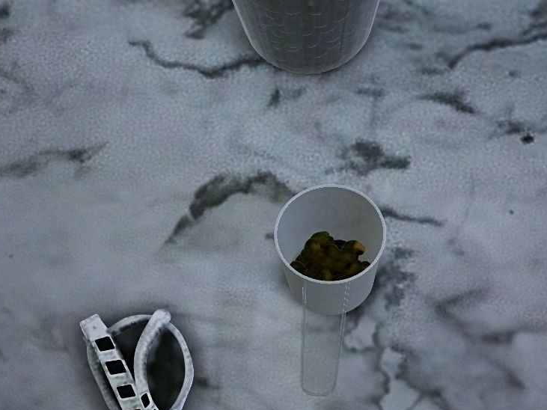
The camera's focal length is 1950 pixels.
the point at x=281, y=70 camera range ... 36 inches.
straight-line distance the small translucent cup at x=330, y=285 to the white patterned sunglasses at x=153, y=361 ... 4 inches.
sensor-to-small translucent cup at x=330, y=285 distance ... 32 inches.
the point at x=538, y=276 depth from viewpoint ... 34 inches.
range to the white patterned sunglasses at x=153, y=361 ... 34 inches.
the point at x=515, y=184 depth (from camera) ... 35 inches.
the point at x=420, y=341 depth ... 34 inches.
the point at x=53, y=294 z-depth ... 34 inches.
